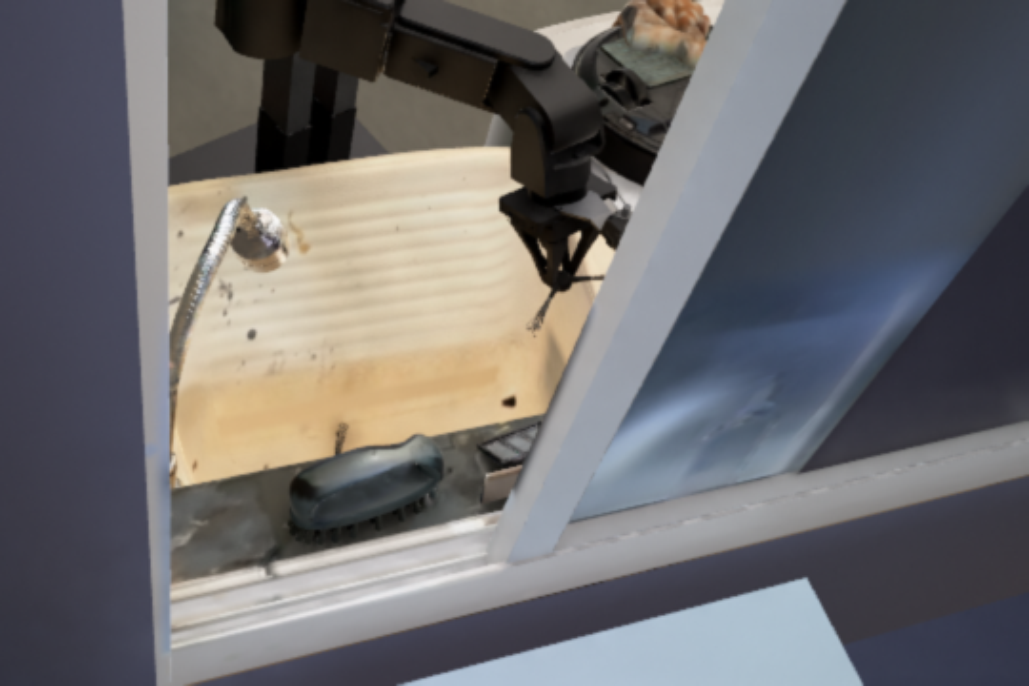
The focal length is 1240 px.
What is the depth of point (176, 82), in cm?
290.6
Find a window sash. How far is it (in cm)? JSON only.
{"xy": [746, 229], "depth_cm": 69.6}
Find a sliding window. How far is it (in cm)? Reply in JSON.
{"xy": [353, 582], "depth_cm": 96.4}
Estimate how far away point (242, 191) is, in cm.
132.9
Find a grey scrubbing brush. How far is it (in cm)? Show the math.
Position in the image: (408, 464)
Edge pixels: (289, 515), (443, 464)
Span in the image = sqrt((443 - 289)^2 + (515 - 464)^2) = 162 px
Real span: about 13.0 cm
Depth = focal length * real span / span in the image = 1240 * 13.0 / 162 = 99.5 cm
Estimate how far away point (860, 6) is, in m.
0.568
